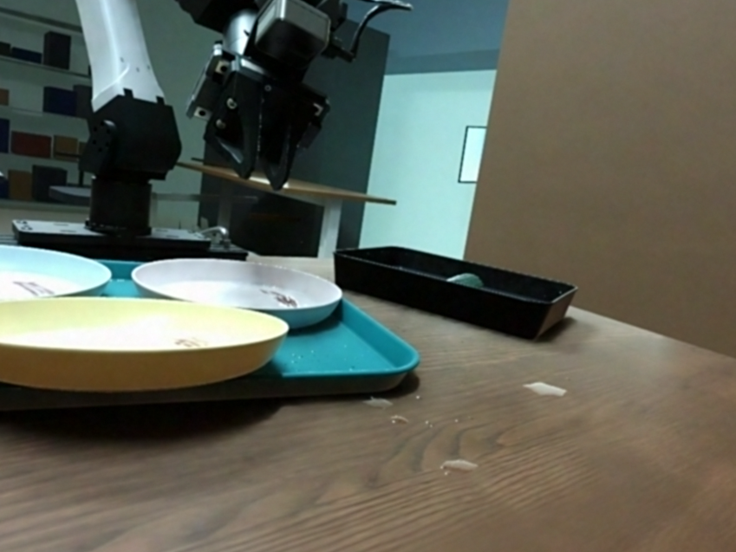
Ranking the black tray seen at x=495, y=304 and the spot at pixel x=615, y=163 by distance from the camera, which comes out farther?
the spot at pixel x=615, y=163
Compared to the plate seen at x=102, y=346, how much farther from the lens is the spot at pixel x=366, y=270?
approx. 302 millimetres
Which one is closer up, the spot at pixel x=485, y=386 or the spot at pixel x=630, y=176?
the spot at pixel x=485, y=386
